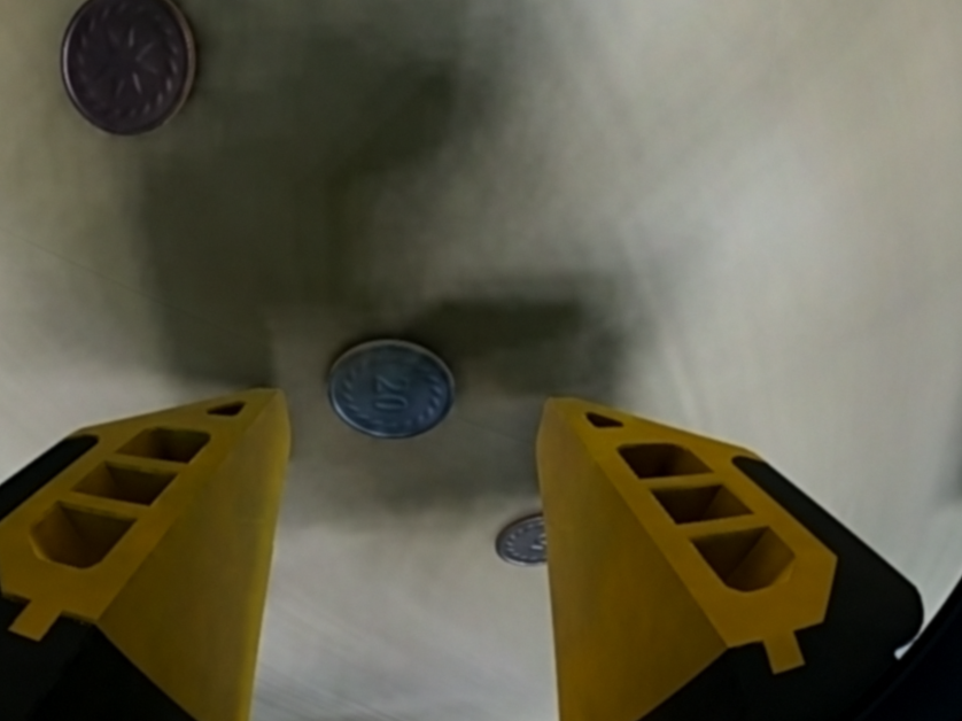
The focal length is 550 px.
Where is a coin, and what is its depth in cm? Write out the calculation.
Position in the image: (395, 379)
Edges: (327, 389), (454, 389)
Size in pixels = 454 - 327 = 127 px
True size ≈ 2.4 cm
Distance = focal length · true size / size in pixels = 550 · 2.4 / 127 = 10.4 cm
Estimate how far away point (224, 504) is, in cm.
6.6
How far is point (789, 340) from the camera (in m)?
0.097
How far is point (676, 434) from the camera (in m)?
0.074
